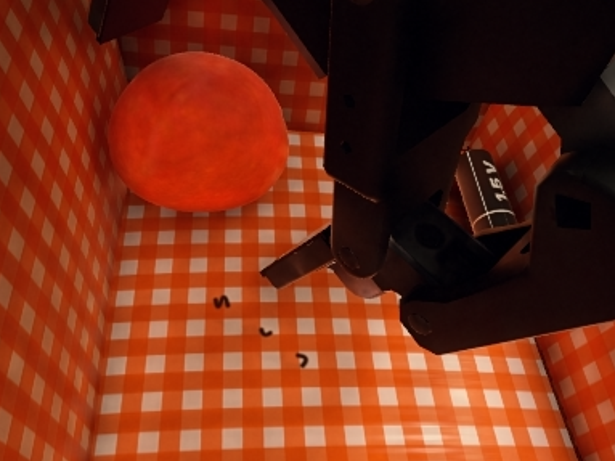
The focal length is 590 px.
- is the orange-red fruit thinner than 0.03 m across
True or false?
- false
- What's the range from the camera to the orange-red fruit? Reply in plain English.
- The distance from the camera to the orange-red fruit is 0.154 m.
